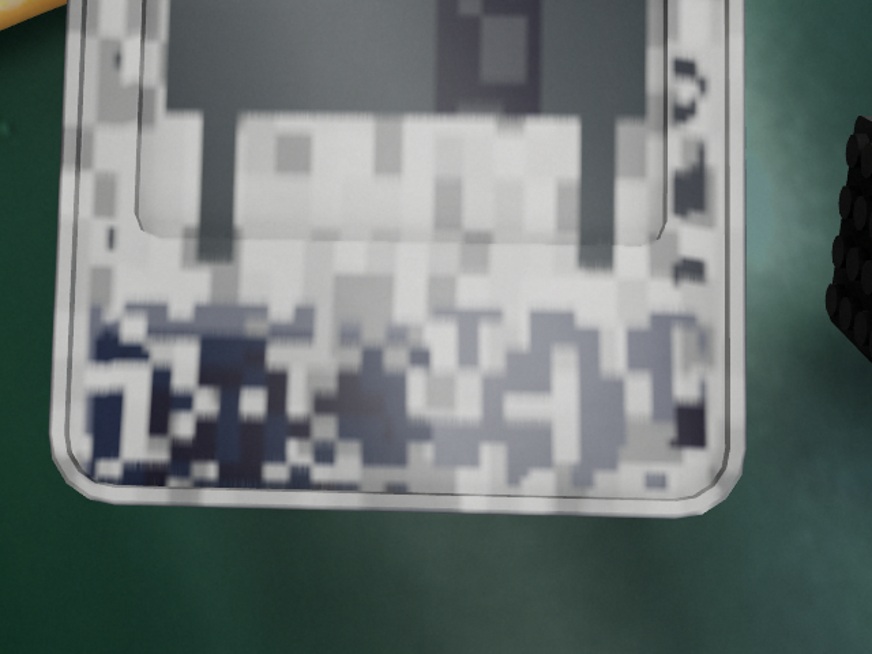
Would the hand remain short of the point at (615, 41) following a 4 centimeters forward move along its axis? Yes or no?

no

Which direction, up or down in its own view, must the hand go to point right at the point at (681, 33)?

up

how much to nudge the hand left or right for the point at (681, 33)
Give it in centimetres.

3.6 right

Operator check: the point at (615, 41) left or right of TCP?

right

